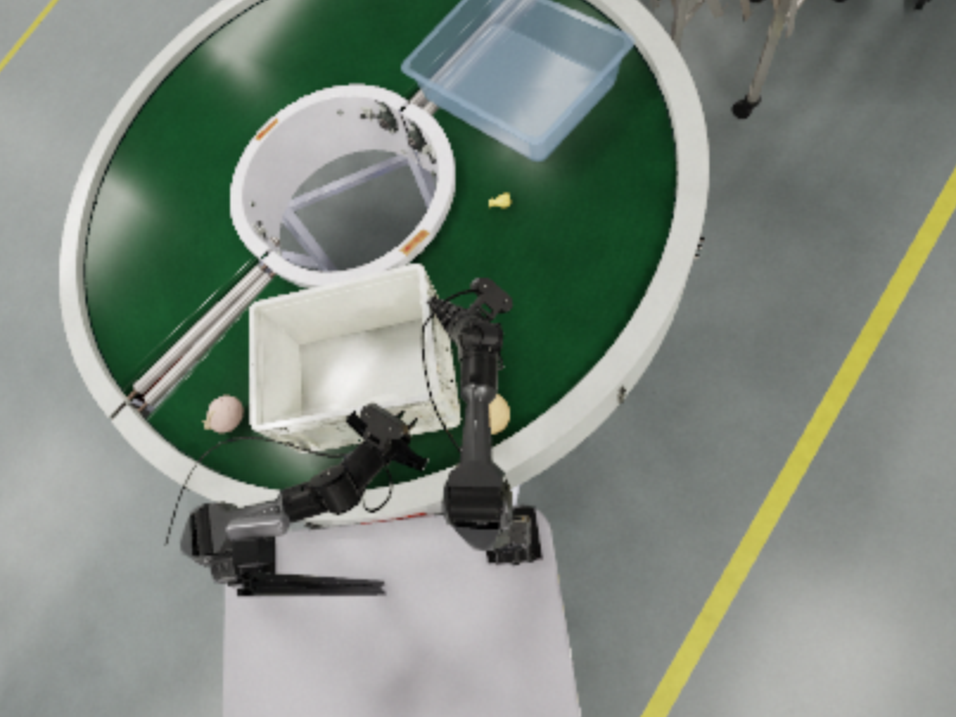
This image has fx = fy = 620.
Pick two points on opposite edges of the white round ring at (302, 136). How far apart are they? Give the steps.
True size: about 59.0 cm
Opposite edges: (266, 265), (422, 109)
Apparent size = sqrt((422 - 266)^2 + (265 - 109)^2) = 221 px
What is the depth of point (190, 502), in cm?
244.3
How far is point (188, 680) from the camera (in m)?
2.213
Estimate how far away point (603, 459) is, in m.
2.042
